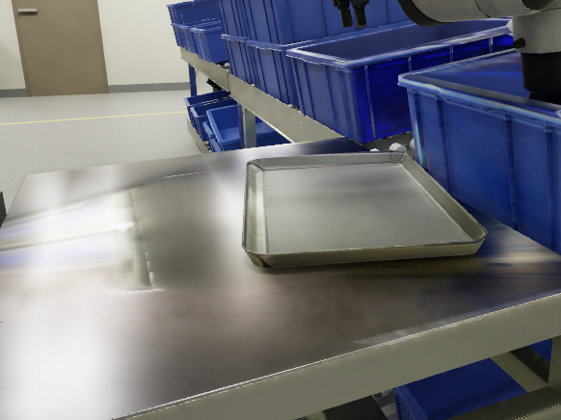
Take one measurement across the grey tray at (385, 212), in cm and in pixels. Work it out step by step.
True size ~ 26.5 cm
Edge pixels: (242, 214), (456, 201)
Size in the image = sqrt((456 - 242)**2 + (214 - 201)**2) = 214 px
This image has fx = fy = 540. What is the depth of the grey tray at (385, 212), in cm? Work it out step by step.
Depth = focal length * true size / size in the image = 540 * 26.5 / 214 = 66.9 cm
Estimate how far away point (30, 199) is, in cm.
76.4
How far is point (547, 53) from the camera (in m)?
0.604
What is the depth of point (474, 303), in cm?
47.9
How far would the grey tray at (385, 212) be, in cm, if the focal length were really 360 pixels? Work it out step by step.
Depth = focal length * true size / size in the image = 360 * 26.5 / 214 = 44.6 cm
